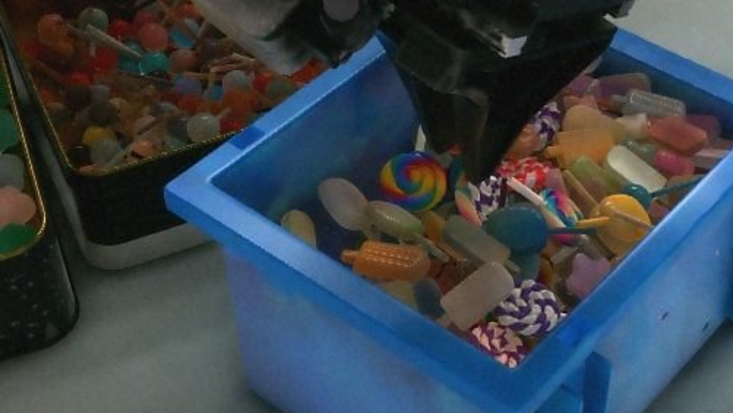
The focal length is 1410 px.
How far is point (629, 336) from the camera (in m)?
0.50
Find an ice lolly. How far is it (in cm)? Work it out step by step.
Location: (638, 101)
Opposite edges: (610, 101), (686, 108)
Size in the image = sqrt((686 - 610)^2 + (108 - 101)^2) = 76 px
True size: about 3.2 cm
Distance from the camera = focal length * true size / size in the image = 1410 * 3.2 / 76 = 59.4 cm
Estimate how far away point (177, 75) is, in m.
0.67
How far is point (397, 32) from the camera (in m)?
0.47
